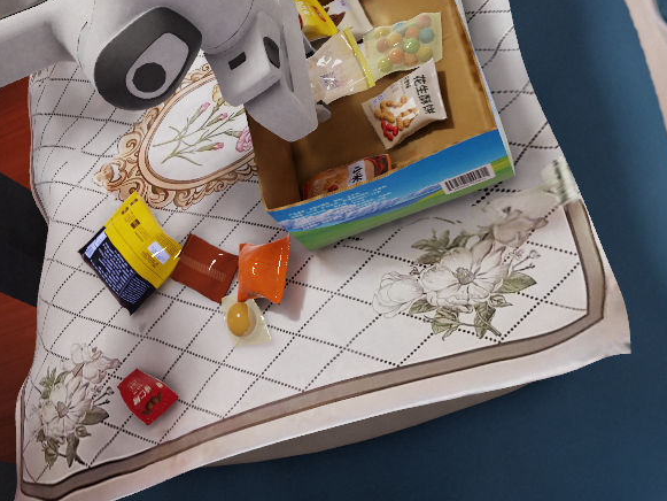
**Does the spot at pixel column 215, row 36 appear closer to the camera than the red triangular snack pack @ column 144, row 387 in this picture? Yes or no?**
yes

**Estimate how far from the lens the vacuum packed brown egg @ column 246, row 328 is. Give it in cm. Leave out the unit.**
89.3

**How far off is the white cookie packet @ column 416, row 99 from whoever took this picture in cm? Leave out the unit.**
88.8

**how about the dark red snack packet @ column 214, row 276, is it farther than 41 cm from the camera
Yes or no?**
yes

